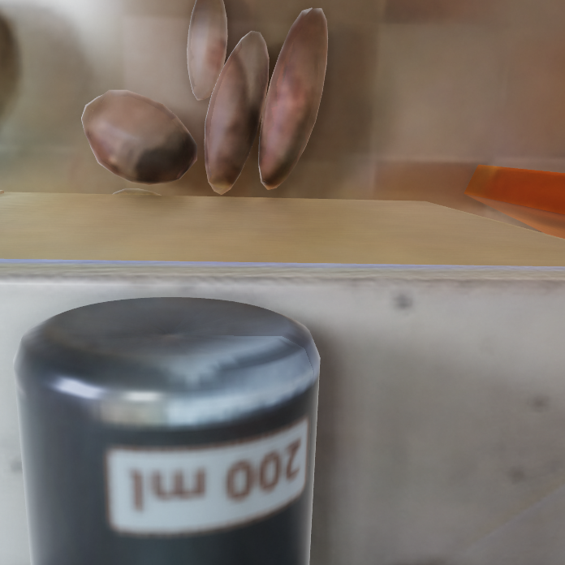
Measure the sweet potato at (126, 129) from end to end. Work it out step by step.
Actual size: about 12.5 cm
Edges: (92, 100), (181, 177)
Apparent size = sqrt((181 - 92)^2 + (177 - 100)^2) = 118 px
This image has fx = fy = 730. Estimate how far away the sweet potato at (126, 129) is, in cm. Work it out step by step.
Depth = focal length * actual size / apparent size = 730 * 12.5 / 118 = 77.3 cm
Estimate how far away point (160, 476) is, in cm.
10.1
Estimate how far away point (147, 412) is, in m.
0.098
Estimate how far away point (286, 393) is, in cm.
10.6
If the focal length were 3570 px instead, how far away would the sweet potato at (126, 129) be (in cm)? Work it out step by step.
Depth = focal length * actual size / apparent size = 3570 * 12.5 / 118 = 378.2 cm
